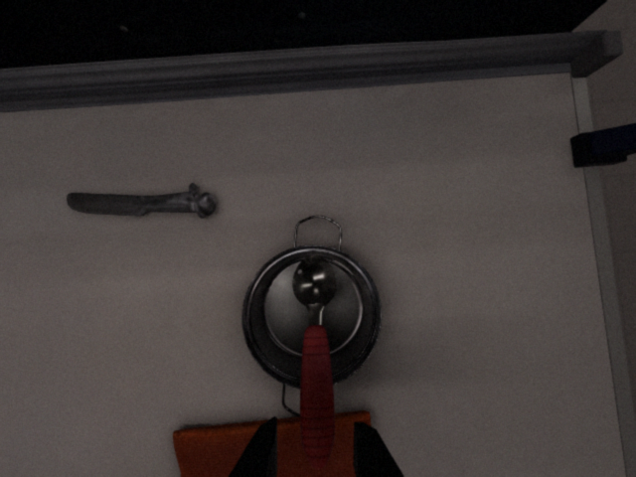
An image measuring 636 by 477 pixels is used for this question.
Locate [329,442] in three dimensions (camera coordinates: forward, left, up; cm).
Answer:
(14.8, -0.7, -12.6)

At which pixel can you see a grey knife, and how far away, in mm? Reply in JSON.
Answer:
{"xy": [142, 206], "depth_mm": 201}

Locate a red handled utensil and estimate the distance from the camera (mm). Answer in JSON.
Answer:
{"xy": [316, 397], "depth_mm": 157}

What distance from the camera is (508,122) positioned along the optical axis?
212 millimetres

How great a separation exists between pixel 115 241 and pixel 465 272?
0.297m

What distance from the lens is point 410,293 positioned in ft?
0.668

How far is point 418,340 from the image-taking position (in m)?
0.201

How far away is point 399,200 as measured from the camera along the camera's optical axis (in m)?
0.208

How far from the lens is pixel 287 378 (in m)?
0.172

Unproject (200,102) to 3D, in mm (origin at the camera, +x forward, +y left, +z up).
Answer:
(210, 103, 118)

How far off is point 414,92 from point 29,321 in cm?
37.9

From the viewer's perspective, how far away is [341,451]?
0.616ft

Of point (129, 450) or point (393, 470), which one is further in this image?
point (129, 450)

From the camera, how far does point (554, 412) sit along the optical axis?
0.199 m

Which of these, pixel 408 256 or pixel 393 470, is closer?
pixel 393 470

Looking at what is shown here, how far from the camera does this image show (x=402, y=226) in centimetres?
20.6

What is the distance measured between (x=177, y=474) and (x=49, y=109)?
1.064 ft

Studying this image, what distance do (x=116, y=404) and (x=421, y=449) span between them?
0.251m
